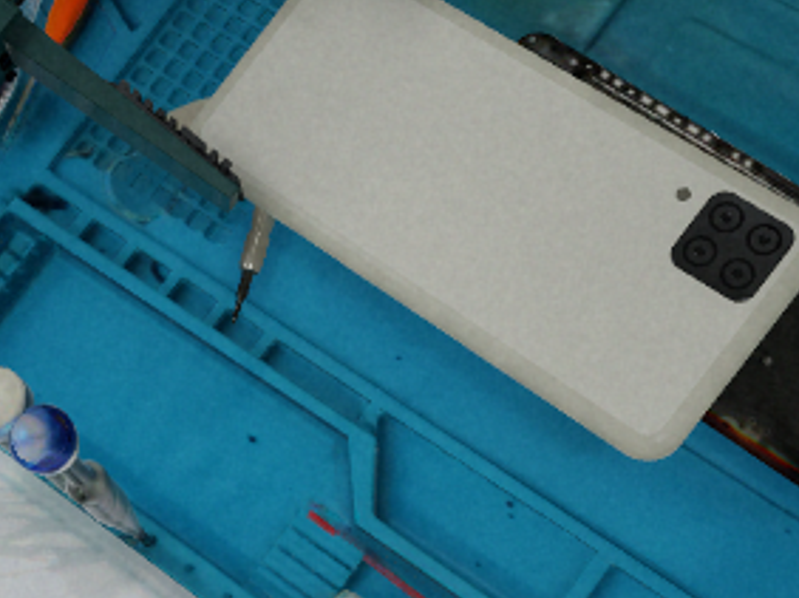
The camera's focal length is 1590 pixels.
Question: What is the length of the white back cover at [409, 157] at its widest or tallest, whichever is longer?
[A] 43.3 centimeters
[B] 16.5 centimeters
[C] 26.7 centimeters
[D] 10.2 centimeters
Answer: [B]

Question: The white back cover at [409, 157] — how wide is it in reality?
[A] 7.8 centimeters
[B] 2.8 centimeters
[C] 13.0 centimeters
[D] 4.6 centimeters
Answer: [A]

